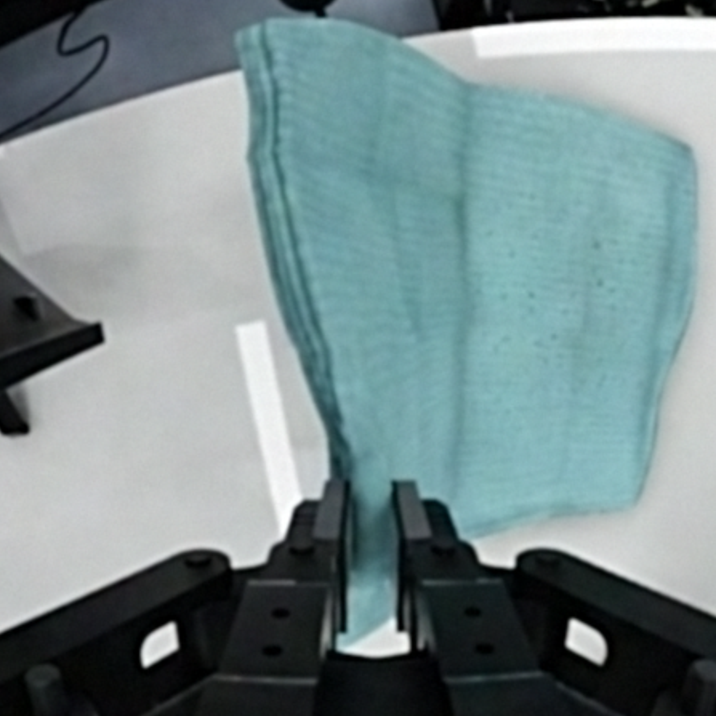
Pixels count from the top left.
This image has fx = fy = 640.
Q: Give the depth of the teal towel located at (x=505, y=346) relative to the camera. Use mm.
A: 282mm
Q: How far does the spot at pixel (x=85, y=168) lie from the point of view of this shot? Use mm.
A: 298mm
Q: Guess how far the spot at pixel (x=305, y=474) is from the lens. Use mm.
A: 323mm
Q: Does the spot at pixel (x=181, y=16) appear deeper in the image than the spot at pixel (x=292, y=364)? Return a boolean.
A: true
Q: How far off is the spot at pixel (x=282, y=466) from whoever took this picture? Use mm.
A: 322mm
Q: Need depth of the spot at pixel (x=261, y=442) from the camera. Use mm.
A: 320mm
